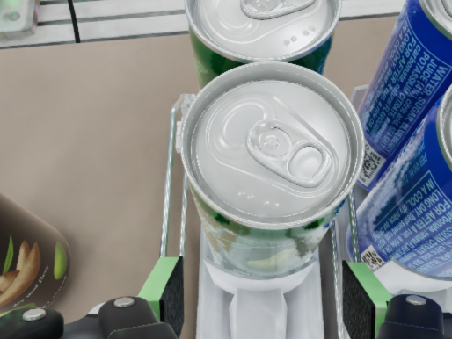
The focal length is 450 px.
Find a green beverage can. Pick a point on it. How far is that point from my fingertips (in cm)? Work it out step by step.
Where the fingertips would meet: pixel (262, 285), depth ≈ 15.4 cm
Green beverage can: pixel (271, 198), depth ≈ 12.3 cm
Ahead = object depth − fingertip depth = 12.3 − 15.4 = -3.1 cm
Right of the fingertips ≈ 0.1 cm
Down from the fingertips ≈ -3.3 cm
Total distance = √(ahead² + right² + down²) = √((-3.1)² + 0.1² + (-3.3)²) = 4.5 cm
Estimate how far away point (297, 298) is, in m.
0.24
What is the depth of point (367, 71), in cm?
30.7
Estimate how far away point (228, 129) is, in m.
0.13
